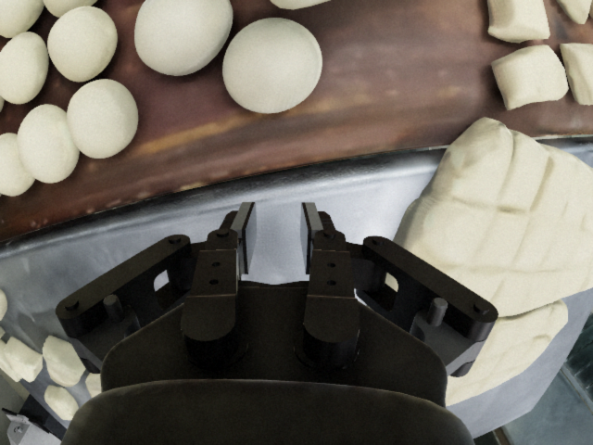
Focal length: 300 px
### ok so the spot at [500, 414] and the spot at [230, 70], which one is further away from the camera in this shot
the spot at [500, 414]

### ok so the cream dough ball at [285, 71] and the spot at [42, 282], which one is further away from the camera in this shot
the spot at [42, 282]

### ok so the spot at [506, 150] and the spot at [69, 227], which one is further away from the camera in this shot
the spot at [69, 227]

